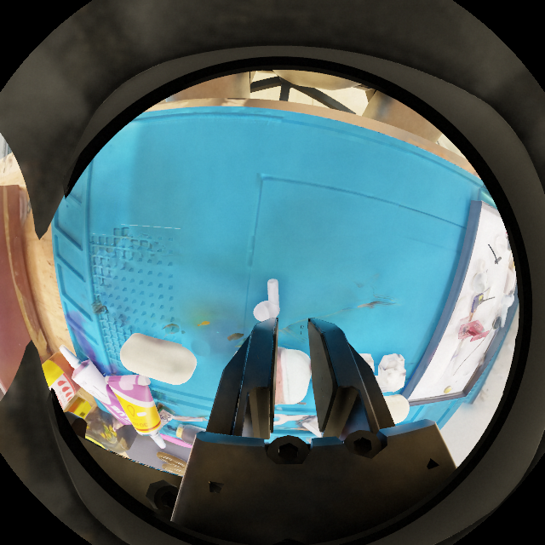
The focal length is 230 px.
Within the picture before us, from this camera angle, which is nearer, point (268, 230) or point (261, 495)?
point (261, 495)

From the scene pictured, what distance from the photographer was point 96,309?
0.140 m

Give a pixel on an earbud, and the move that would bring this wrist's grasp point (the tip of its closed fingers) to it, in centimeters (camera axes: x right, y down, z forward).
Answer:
(264, 312), offset (-1.4, 0.0, 2.5)

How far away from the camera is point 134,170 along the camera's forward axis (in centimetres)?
11.3

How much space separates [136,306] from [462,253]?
0.242m

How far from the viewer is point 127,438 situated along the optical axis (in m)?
0.172

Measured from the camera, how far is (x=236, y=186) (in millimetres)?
117

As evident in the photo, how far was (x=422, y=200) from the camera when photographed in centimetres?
11.6

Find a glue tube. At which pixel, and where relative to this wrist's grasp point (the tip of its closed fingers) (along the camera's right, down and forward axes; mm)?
(140, 403), offset (-126, 91, 45)

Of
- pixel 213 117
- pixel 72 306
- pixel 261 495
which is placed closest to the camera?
pixel 261 495

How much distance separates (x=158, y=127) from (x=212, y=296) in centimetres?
11.3

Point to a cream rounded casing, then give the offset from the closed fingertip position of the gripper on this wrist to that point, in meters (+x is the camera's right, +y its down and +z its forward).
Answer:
[394,376], offset (0.080, 0.053, 0.032)

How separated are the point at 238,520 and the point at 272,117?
0.466 ft

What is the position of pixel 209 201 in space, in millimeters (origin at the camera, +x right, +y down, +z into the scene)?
(-36, -40, 119)

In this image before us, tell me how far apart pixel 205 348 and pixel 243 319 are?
1.47 inches

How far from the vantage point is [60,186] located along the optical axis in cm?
1.0

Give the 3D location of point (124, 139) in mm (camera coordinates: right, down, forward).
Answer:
(-96, -87, 106)

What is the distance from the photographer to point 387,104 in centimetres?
16.5

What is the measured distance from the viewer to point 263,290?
134mm

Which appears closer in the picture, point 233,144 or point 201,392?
point 233,144

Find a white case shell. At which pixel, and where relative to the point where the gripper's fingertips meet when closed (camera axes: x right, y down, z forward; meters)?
[137, 357], offset (-0.102, 0.034, 0.023)
